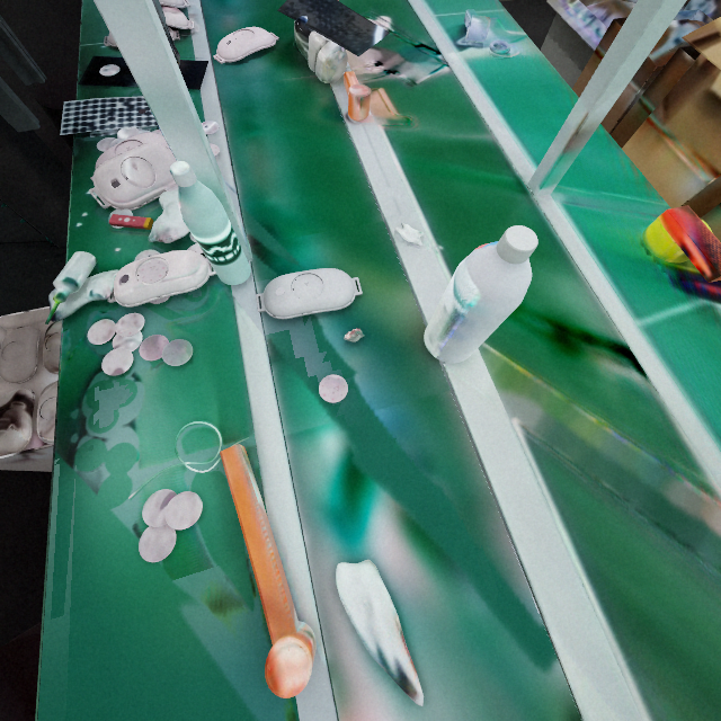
Tell me the distance from the viewpoint to the spot at [29, 122]. (Unit: centimeters) A rough figure will do. Reply in plain English. Close to 34 cm.
I want the one farther from the camera, the spot at [412, 343] or the spot at [349, 216]. Reply in plain English. That's the spot at [349, 216].
how far apart the white housing near [286, 303] and the spot at [354, 219]
(Unit: centimeters) A rough figure will do. Reply in plain English. Somewhere around 27 cm.
How far off is the spot at [410, 465] from the spot at [412, 343]? (Unit: centimeters) A rough figure will do. Reply in plain English. 22 cm
Tell me the distance between the camera and the white housing near [286, 303]. (Unit: centimeters) A rough figure will do. Reply in plain English. The camera is 56 cm from the white housing near [286, 303].
